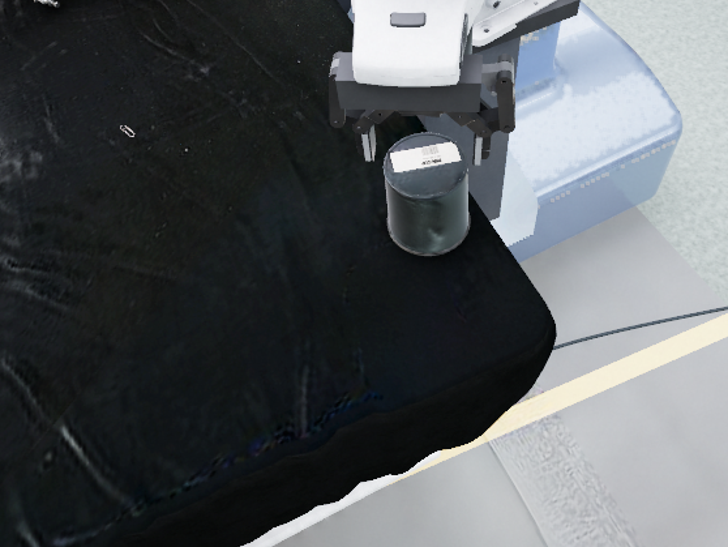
[INFO] more remote of the spot at x=615, y=110 and the spot at x=86, y=518: The spot at x=615, y=110
[INFO] sensor-to-spot at x=214, y=363 distance: 0.678 metres
[INFO] depth at the spot at x=565, y=123: 1.327 metres
[INFO] nearer the camera, the spot at x=88, y=509 or the spot at x=518, y=73: The spot at x=88, y=509
[INFO] 3D dist the spot at x=88, y=509 to the spot at x=214, y=363: 0.168 metres
[INFO] the spot at x=565, y=123 to the spot at x=518, y=73 straight line: 0.141 metres
[INFO] the spot at x=615, y=110 / the spot at x=85, y=377 distance: 1.093 metres
